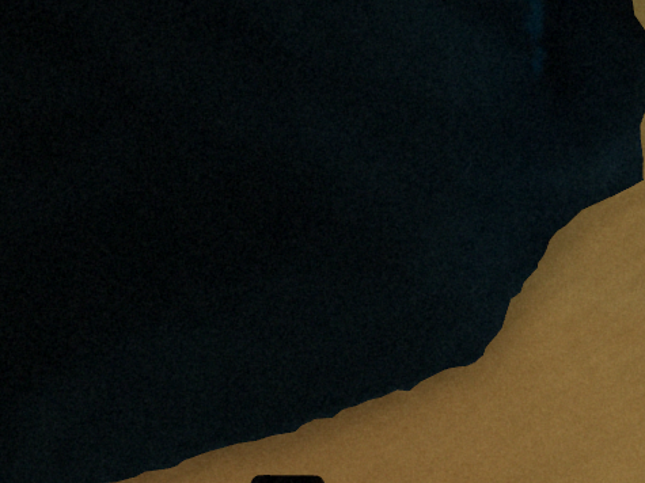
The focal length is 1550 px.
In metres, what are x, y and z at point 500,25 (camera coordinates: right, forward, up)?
(0.035, 0.306, 0.043)

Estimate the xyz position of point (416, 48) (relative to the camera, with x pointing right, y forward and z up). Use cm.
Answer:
(1.8, 30.6, 3.8)

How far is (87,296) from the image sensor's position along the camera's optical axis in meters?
0.305

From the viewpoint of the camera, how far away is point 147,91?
11.50 inches

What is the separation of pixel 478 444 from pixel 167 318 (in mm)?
88

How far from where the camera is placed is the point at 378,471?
35.5 centimetres

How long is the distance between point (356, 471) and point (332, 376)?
3.3 centimetres

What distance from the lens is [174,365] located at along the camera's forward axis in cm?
31.7

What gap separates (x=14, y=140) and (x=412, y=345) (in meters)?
0.097

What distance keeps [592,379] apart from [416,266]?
0.063m

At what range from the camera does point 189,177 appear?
0.303 metres

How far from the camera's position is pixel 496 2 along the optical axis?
0.999 ft

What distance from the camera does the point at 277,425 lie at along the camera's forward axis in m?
0.332

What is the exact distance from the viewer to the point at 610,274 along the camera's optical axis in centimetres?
35.3

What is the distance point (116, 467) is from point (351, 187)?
7.5cm

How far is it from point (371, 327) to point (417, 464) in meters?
0.046

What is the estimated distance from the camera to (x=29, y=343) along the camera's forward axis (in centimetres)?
30.5

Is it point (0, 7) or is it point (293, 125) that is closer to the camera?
point (0, 7)

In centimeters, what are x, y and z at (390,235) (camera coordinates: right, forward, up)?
(1.4, 32.1, 0.1)
